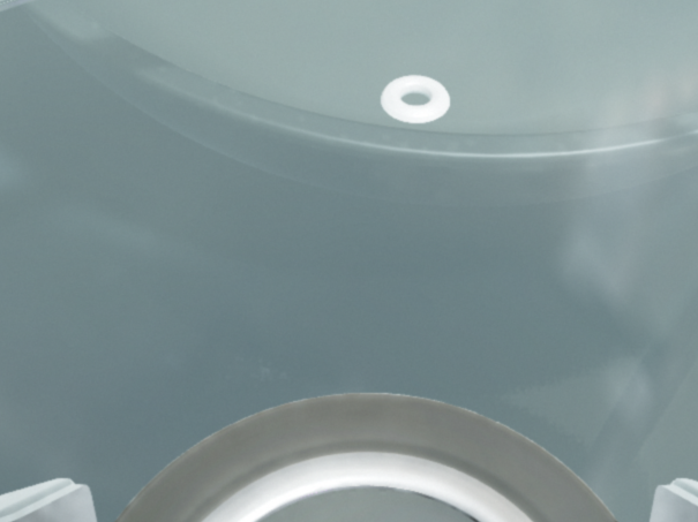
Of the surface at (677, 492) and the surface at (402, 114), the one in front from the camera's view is the surface at (677, 492).
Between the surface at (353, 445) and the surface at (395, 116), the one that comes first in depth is the surface at (353, 445).
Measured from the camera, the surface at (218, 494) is 10.1 cm away.
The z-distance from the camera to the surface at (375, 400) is 10.7 cm.
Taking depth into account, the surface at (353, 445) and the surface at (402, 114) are 6.4 cm apart.
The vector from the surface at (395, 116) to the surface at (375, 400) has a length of 6.0 cm.
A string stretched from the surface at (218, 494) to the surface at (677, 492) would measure 3.5 cm.
